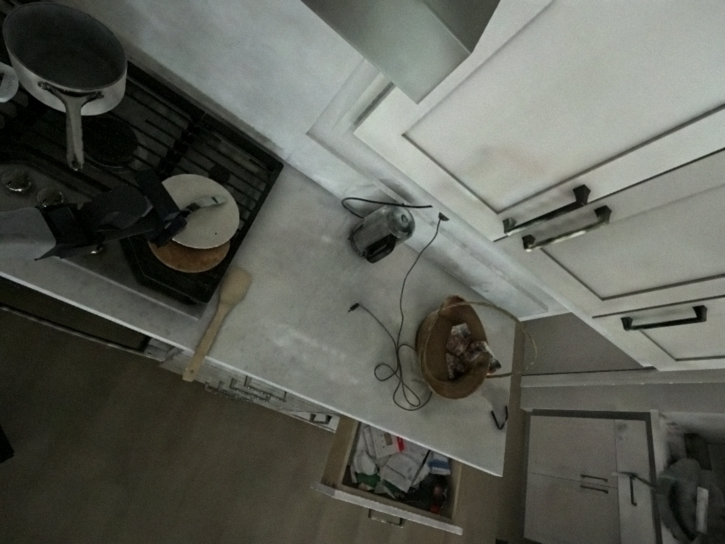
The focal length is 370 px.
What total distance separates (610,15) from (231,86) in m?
0.871

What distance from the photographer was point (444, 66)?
0.882 feet

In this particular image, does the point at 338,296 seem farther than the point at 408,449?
No

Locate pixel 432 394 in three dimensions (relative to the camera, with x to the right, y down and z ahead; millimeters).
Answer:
(234, 409, 1232)

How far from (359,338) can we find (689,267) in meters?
0.791

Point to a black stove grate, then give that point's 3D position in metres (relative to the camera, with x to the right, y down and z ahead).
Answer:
(30,117), at (-0.709, -0.329, 0.785)

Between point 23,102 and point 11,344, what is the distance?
1.025 m

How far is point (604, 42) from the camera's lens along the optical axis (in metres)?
0.411

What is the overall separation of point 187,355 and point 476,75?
1.015 m

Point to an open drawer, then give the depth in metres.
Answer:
[341, 436], 1.185 metres

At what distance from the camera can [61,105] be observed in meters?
0.775

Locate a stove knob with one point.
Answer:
[13,183]

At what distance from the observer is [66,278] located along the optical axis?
0.772m

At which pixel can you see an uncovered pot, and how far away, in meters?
(77, 79), 0.839 meters

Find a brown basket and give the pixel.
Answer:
(471, 378)

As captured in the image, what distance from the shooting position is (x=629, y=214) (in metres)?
0.591

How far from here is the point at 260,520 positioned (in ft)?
5.533

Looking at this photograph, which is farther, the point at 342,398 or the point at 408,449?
the point at 408,449

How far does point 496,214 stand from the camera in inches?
26.63

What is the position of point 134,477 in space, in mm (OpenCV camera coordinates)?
(-917, 829, 1480)

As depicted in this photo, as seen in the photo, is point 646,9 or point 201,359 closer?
point 646,9

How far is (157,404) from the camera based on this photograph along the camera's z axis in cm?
158.8
